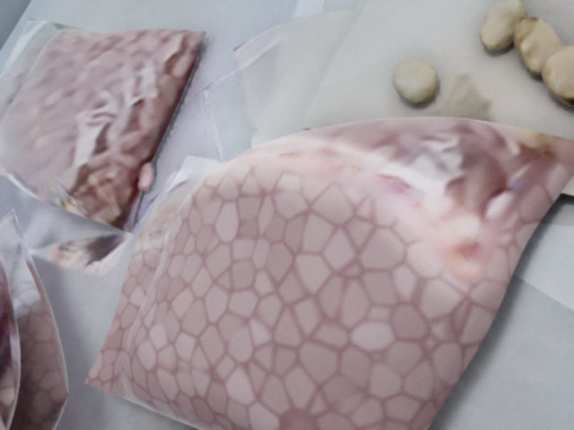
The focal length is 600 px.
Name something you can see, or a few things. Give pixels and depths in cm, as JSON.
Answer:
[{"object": "peanut", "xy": [541, 41], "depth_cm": 20.1}]

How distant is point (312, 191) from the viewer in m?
0.21

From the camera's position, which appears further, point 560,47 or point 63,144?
point 63,144

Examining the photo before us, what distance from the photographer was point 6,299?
0.31 metres

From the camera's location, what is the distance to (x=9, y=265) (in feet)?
1.25

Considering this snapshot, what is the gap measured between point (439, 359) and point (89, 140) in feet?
0.87

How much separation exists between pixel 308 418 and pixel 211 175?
4.17 inches

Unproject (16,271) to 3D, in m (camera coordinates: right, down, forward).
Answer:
(-0.170, 0.036, 0.377)

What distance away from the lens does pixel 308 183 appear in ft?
0.69

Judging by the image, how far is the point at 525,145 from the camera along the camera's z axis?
0.19 m

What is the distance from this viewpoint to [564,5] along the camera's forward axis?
0.693 feet

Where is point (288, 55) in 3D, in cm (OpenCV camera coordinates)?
(0.1, -7.9, 29.5)

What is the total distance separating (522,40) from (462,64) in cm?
2.7

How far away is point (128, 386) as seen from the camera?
26.7 centimetres

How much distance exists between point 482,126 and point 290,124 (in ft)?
0.35

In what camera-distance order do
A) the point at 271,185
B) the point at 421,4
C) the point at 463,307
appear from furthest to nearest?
1. the point at 421,4
2. the point at 271,185
3. the point at 463,307

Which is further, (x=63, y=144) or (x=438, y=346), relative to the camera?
(x=63, y=144)

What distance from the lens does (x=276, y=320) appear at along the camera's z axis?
20.3 centimetres
